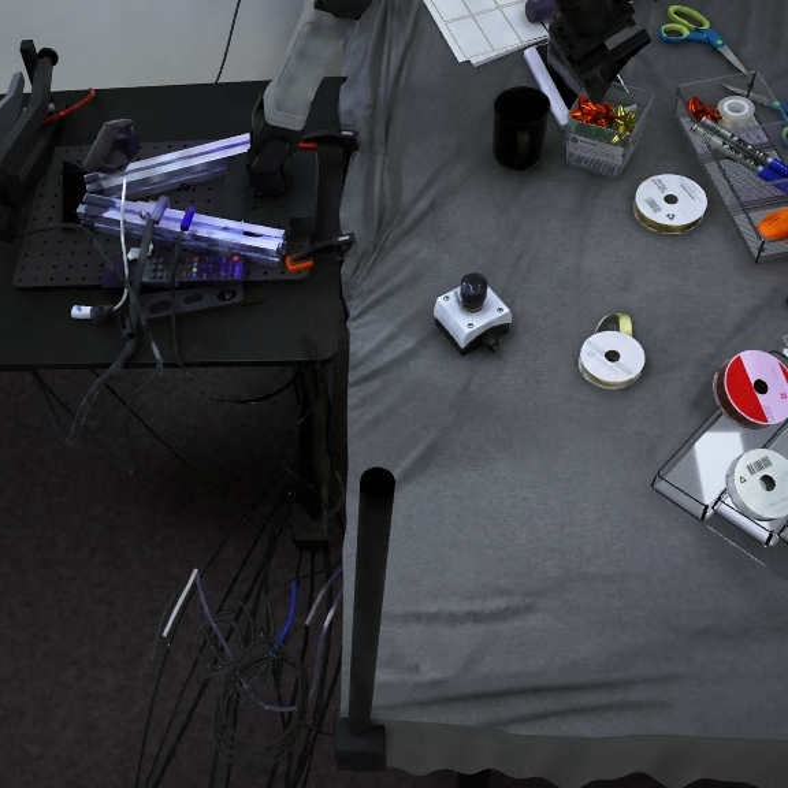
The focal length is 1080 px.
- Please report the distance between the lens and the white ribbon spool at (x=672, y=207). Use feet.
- 5.1 feet
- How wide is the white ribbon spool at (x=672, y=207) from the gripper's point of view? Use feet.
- 0.3 feet
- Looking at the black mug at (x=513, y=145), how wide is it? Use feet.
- 0.3 feet
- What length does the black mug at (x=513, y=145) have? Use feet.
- 0.4 feet
